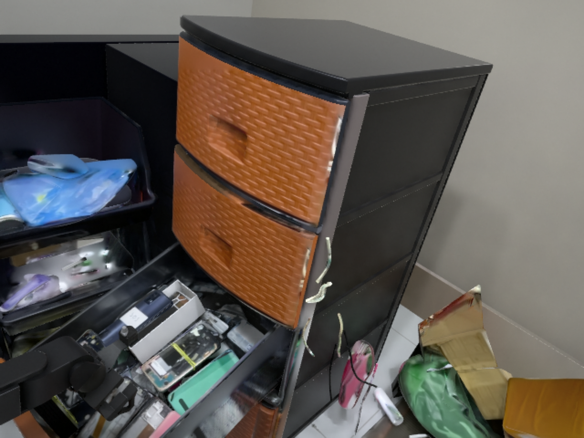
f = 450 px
Comparing the blue bag located at (71, 197) and the cardboard box located at (478, 353), the smaller distance from the camera belongs to the blue bag.
Between point (199, 50) and the white box located at (144, 348), the greater distance from the camera belongs to the white box located at (144, 348).
The nearer to the camera, of point (119, 17) and the drawer located at (257, 262), is the drawer located at (257, 262).
Seen from the camera, point (518, 57) lies at a depth of 124.7 centimetres.
The image puts point (69, 192) at a depth of 96.8 centimetres.
